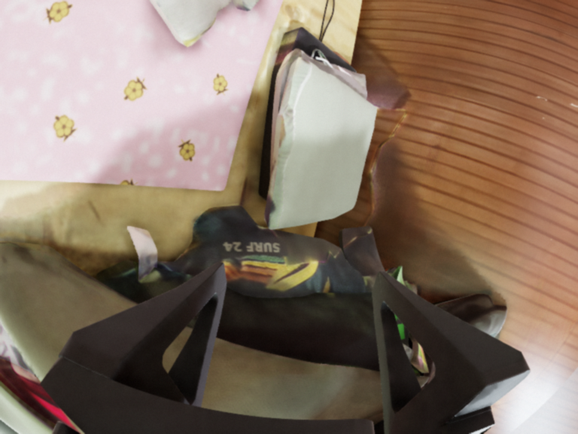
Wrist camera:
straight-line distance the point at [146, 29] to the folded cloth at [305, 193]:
26.0 cm
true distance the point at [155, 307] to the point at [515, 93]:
52.2 cm
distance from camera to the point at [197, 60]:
22.5 cm
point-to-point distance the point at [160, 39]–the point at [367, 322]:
37.7 cm
